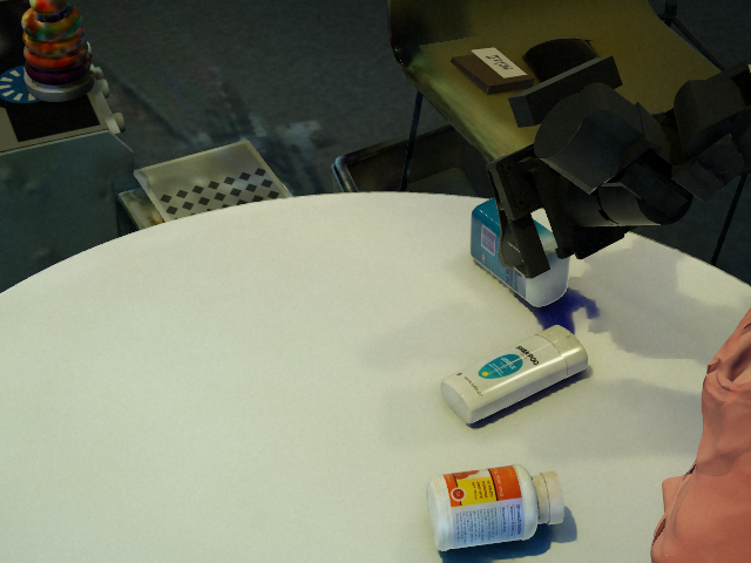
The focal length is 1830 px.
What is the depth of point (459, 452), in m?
1.456
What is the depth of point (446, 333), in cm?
156.4
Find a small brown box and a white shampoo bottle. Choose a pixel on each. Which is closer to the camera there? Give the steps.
Small brown box: pixel (505, 73), depth ≈ 249.9 cm
White shampoo bottle: pixel (515, 373), depth ≈ 148.4 cm
Compare the depths: 148.4 < 249.9
Closer to the camera: white shampoo bottle
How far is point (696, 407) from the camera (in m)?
1.491
